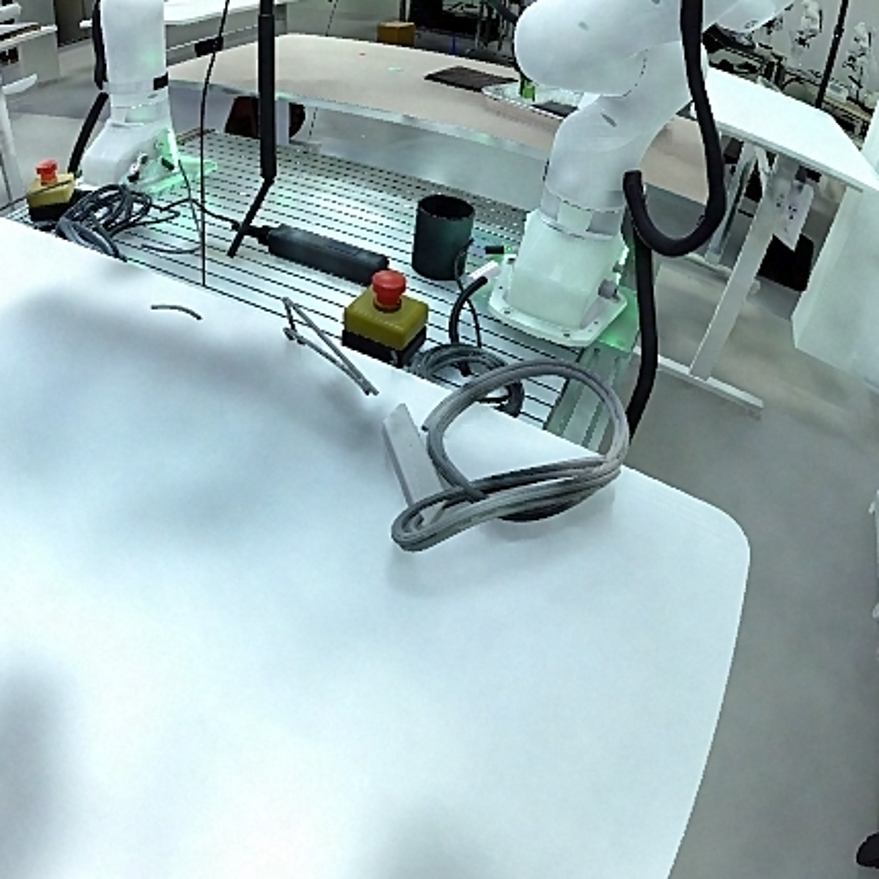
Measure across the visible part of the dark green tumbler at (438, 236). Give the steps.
Actual size ≈ 7.5 cm
Edges: (413, 234), (468, 240)
Apparent size = √((468 - 413)² + (240 - 234)²) = 55 px
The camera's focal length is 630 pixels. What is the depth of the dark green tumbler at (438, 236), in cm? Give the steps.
Depth = focal length · actual size / apparent size = 630 · 7.5 / 55 = 85.9 cm
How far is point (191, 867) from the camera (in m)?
0.26
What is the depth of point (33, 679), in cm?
32.8
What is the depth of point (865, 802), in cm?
91.0
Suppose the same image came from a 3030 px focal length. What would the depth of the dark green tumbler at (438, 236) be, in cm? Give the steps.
Depth = focal length · actual size / apparent size = 3030 · 7.5 / 55 = 413.2 cm
